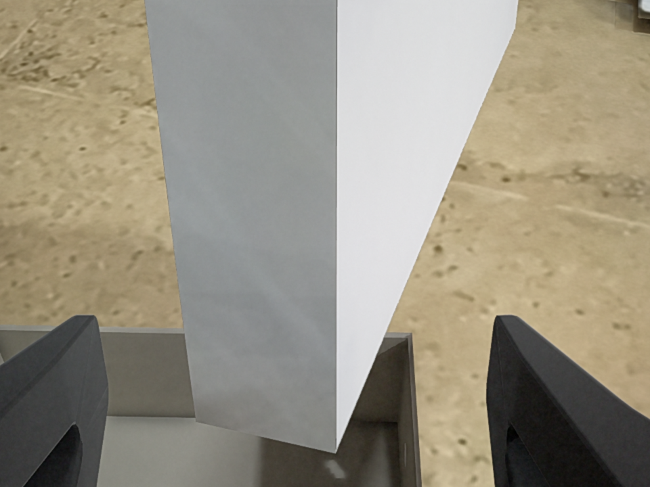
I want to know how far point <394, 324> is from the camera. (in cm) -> 53.8 cm
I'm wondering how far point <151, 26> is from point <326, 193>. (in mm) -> 31 mm
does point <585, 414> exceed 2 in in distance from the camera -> Yes
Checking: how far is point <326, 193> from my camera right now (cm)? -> 13.1 cm
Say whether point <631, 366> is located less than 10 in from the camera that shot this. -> No
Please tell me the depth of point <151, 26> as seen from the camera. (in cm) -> 12.4 cm
